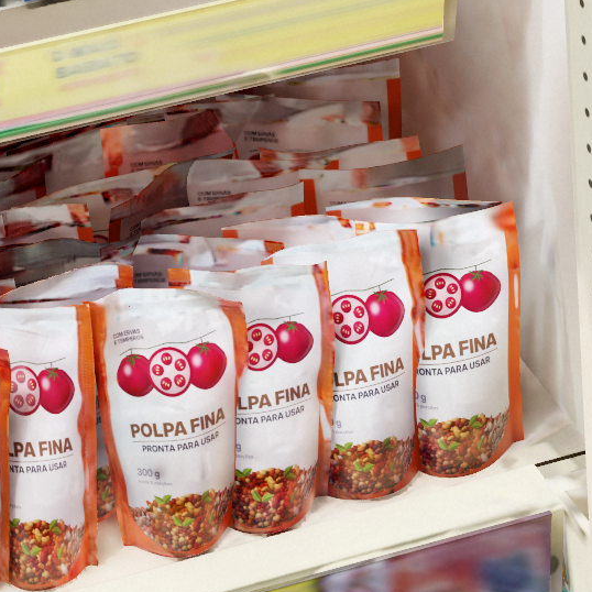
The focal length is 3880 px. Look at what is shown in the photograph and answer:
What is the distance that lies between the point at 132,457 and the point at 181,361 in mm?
70

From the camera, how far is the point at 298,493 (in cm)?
248.9

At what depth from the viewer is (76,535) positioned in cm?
245.5

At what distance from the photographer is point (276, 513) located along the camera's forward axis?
8.150 ft

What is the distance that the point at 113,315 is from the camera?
2432 millimetres

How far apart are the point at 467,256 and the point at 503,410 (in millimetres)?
113

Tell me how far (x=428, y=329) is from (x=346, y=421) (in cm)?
8.0

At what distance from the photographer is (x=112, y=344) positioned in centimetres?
243.2

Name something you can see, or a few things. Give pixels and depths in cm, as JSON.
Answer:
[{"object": "standing white sachet", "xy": [173, 450], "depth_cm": 244.7}]

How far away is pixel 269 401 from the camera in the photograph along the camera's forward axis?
246.5 cm

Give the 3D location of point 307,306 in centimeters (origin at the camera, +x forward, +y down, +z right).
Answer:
(244.9, 0.7, 0.7)

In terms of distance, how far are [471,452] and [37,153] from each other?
1.179ft

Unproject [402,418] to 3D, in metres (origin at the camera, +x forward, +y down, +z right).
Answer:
(2.502, 0.079, 0.068)

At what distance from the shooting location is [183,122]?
263.2cm

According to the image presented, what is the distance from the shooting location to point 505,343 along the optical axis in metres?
2.516
